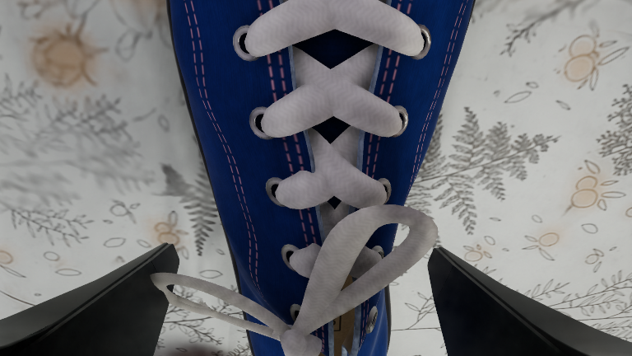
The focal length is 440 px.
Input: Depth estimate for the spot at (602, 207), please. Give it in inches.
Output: Somewhere near 7.4 inches.
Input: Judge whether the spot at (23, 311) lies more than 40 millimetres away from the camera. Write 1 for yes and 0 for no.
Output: 1
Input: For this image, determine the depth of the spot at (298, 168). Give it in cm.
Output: Close to 10.6 centimetres.
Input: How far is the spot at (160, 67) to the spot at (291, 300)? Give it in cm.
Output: Roughly 9.3 centimetres.
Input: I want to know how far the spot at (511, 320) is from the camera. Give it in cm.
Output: Close to 9.3 centimetres.
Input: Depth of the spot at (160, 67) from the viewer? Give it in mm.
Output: I'd say 153 millimetres.
